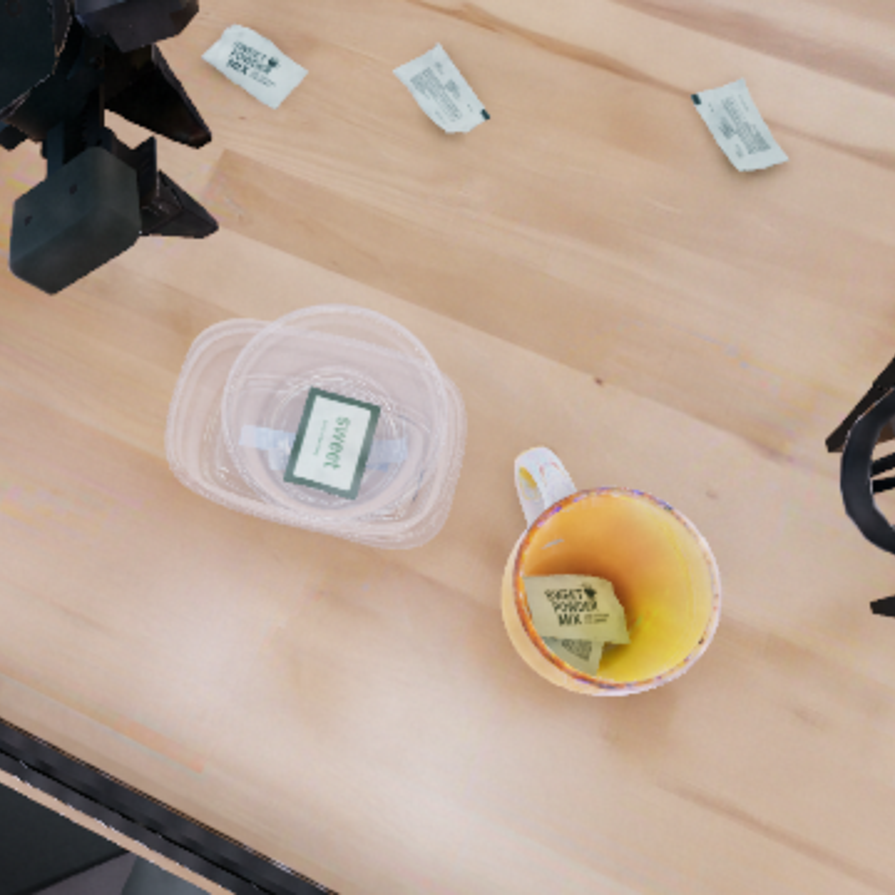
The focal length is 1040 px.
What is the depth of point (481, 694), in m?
0.530
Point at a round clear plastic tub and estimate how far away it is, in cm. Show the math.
Position in the image: (312, 339)
Opposite edges: (256, 335), (415, 494)
Span in the image = √((415 − 256)² + (494 − 335)²) = 225 px
Physical span ≈ 10.7 cm
Distance = focal length × physical span / span in the image = 1040 × 10.7 / 225 = 49.5 cm
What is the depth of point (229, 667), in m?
0.541
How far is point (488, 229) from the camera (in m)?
0.603
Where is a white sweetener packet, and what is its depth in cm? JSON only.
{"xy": [443, 110], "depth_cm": 62.3}
